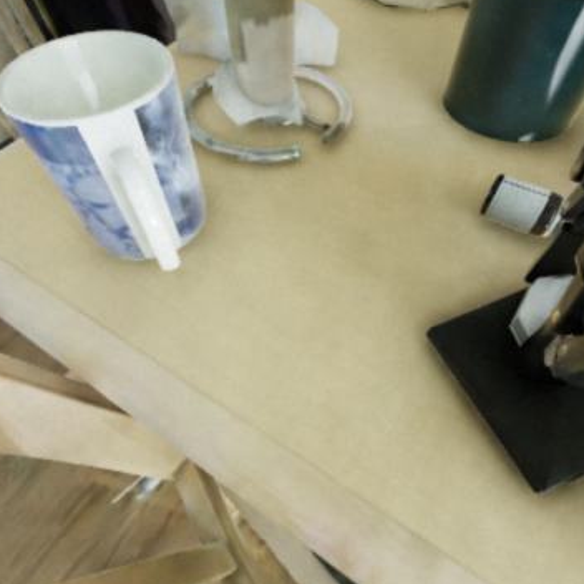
What distance separates the kitchen roll holder at (203, 82) from the camera?
[A] 18 cm
[B] 34 cm
[C] 116 cm
[D] 63 cm
B
What distance separates the black flat case at (483, 337) from the camera?
[A] 19 cm
[B] 45 cm
[C] 29 cm
[D] 12 cm
A
What distance separates the small dropper bottle at (541, 209) from the camera?
[A] 13 cm
[B] 4 cm
[C] 7 cm
[D] 22 cm
D
